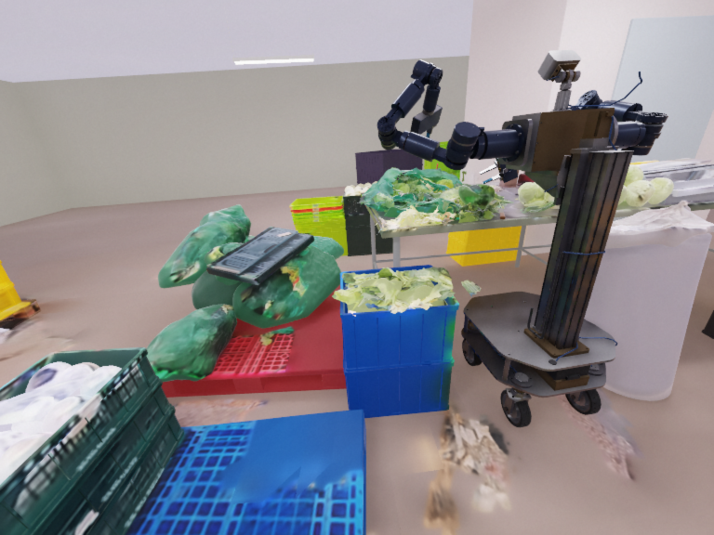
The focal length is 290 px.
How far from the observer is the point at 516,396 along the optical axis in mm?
1293

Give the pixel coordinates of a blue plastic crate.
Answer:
[410,340]

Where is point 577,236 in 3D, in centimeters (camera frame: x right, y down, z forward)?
(81.1, -11.4, 106.2)

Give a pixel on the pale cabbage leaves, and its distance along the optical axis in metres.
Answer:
[412, 215], 1.578 metres

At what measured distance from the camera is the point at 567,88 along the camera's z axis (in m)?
1.074

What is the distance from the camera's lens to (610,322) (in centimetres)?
133.1

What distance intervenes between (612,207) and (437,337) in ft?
2.585

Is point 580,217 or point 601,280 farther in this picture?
point 601,280

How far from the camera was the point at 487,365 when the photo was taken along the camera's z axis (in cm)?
137.6

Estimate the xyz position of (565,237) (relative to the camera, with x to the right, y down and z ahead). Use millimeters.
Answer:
(793, -115, 1100)

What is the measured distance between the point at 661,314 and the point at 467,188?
1014mm

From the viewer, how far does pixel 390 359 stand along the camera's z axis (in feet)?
4.334

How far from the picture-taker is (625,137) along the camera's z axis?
1.141 m

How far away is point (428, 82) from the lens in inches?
46.64

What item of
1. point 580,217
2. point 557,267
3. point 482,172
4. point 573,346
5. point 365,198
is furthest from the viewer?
point 365,198

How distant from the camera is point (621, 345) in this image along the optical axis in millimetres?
1363

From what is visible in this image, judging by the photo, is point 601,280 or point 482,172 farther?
point 482,172

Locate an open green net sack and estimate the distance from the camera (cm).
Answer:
(413,178), 206.1 cm

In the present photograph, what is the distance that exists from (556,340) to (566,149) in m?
0.772

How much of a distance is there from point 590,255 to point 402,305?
2.342 ft
